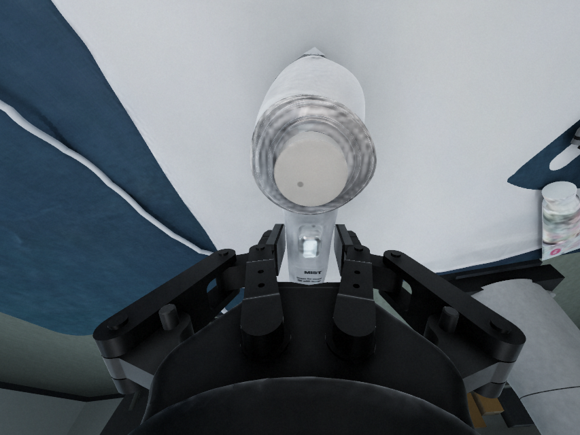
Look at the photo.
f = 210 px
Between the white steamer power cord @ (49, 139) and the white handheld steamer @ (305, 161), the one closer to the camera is the white handheld steamer.
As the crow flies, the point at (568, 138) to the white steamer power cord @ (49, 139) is 20.2 inches.
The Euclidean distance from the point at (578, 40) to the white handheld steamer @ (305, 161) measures 10.2 inches.
